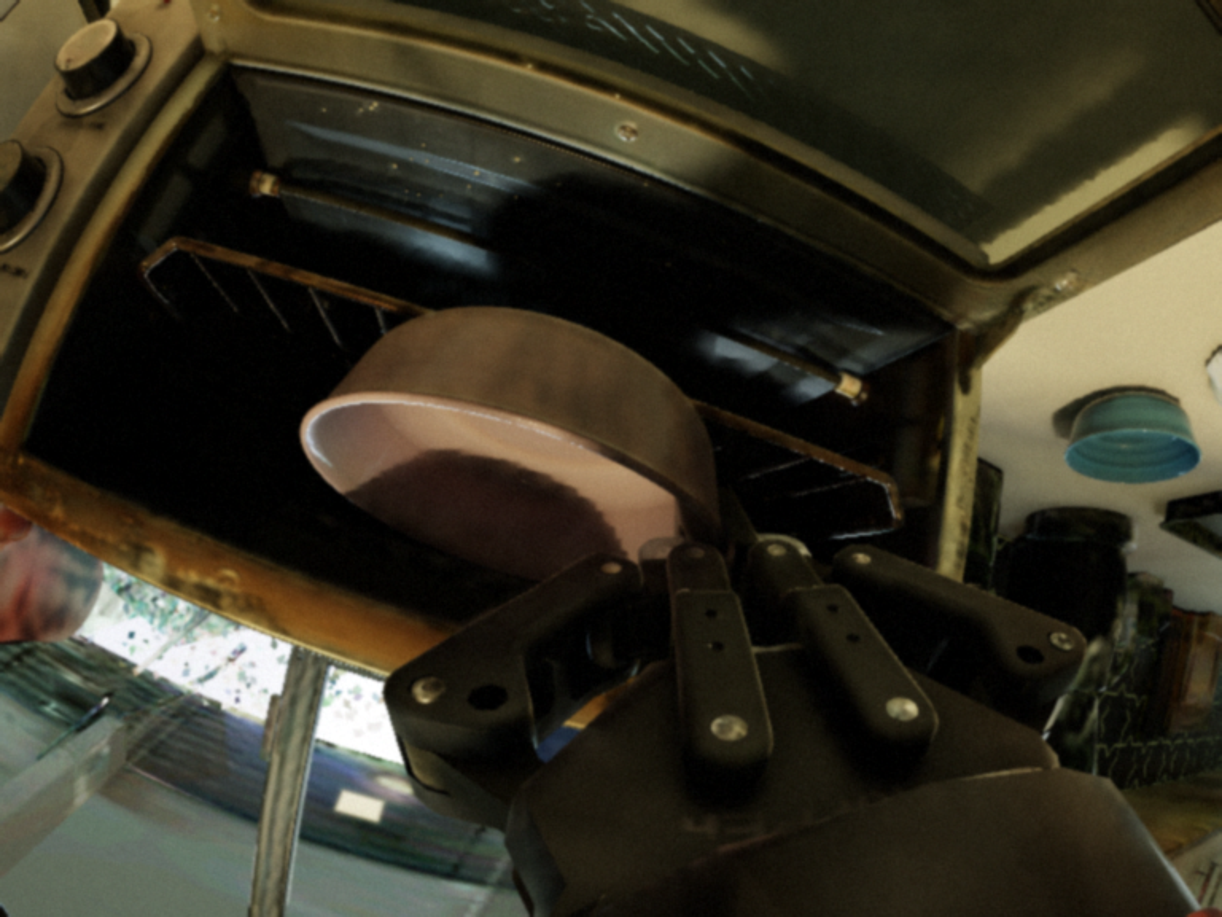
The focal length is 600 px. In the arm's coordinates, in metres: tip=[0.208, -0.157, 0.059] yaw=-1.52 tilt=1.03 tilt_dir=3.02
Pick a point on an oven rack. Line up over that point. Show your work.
Oven rack: at (183, 244)
Spot straight below the gripper: (763, 212)
Gap right in the picture: about -0.190 m
Gap up in the picture: about 0.031 m (measured in the arm's xy plane; from this camera angle, the point appears below the landing spot)
Picture right, in the arm's axes = (cos(yaw), sin(yaw)) = (cos(-1.52), sin(-1.52)) = (0.051, -0.999)
Picture up, in the arm's axes = (-sin(yaw), cos(yaw)) = (0.999, 0.051)
Move = gap right * picture right + gap up * picture up = -0.190 * (0.051, -0.999) + 0.031 * (0.999, 0.051) = (0.021, 0.191) m
New position = tip + move = (0.208, -0.157) + (0.021, 0.191) = (0.229, 0.034) m
Distance to move = sqrt(0.021^2 + 0.191^2) = 0.192 m
Lined up already (within 0.02 m)? 0.192 >= 0.02, so no
